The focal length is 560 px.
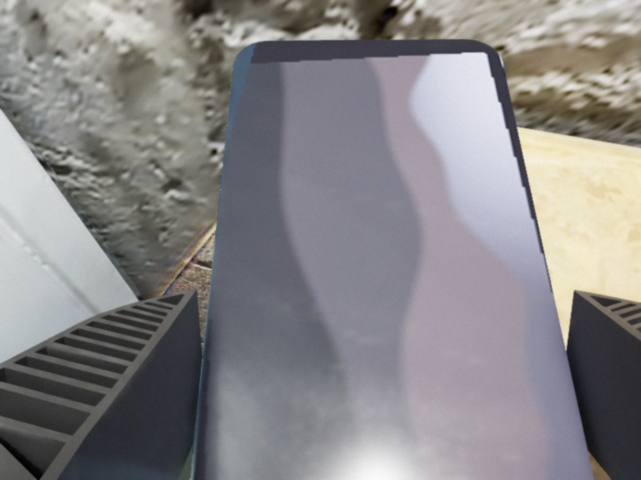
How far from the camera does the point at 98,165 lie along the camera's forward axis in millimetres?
313

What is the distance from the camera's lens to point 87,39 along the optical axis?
0.715 feet

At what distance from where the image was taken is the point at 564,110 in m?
0.20

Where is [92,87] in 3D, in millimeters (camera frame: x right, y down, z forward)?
(-99, -67, 245)

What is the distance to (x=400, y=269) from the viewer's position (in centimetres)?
11.9

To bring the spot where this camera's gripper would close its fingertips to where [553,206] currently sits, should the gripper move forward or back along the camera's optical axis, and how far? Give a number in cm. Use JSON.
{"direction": "forward", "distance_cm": 5.5}

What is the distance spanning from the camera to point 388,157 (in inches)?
5.23

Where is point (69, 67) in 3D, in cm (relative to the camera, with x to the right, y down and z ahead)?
(-10.6, -7.3, 23.8)

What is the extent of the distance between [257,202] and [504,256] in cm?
5.5

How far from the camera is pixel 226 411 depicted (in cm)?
10.5

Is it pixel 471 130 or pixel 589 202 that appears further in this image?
pixel 589 202

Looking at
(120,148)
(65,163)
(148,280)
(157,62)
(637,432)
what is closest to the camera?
(637,432)

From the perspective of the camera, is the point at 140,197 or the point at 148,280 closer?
the point at 140,197

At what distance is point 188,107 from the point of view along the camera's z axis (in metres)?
0.23

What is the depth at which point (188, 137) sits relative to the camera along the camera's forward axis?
9.83 inches

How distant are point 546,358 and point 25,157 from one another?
276 mm

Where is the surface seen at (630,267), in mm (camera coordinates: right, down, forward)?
(92, 8, 166)

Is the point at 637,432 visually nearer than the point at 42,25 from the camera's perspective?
Yes

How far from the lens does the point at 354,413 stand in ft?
0.34

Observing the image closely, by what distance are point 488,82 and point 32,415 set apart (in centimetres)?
12.5

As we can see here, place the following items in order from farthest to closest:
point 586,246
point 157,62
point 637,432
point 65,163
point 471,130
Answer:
point 65,163, point 157,62, point 586,246, point 471,130, point 637,432

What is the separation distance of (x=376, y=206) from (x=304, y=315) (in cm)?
3.1

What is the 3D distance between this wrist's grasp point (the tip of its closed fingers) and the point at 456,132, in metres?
0.05

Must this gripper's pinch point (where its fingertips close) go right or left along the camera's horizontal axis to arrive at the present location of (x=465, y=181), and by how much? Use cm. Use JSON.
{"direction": "right", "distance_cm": 2.1}

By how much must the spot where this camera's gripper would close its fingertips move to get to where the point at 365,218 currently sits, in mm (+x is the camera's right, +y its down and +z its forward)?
(-3, -24, 2)

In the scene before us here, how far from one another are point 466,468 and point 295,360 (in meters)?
0.04
